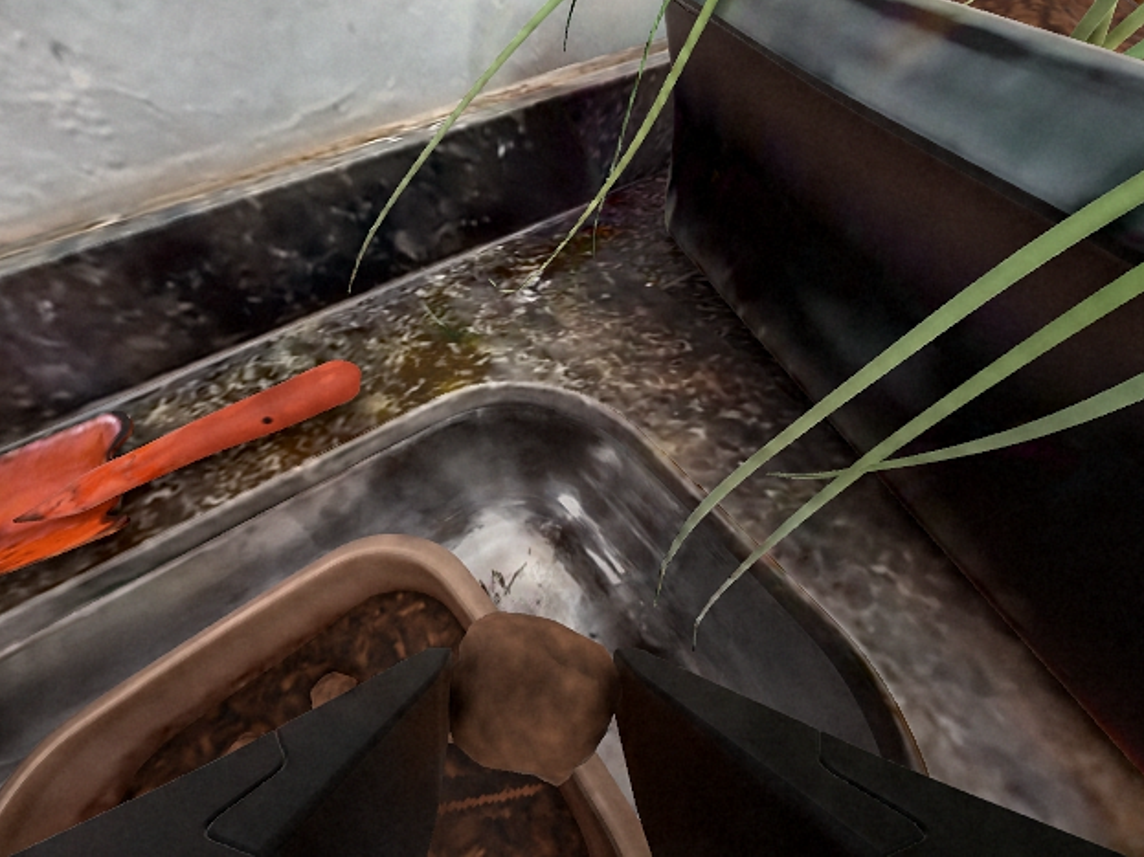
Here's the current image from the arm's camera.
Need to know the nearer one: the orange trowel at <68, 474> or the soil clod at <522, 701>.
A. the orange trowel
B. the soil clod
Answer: B
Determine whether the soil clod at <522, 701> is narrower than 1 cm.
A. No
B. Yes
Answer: A
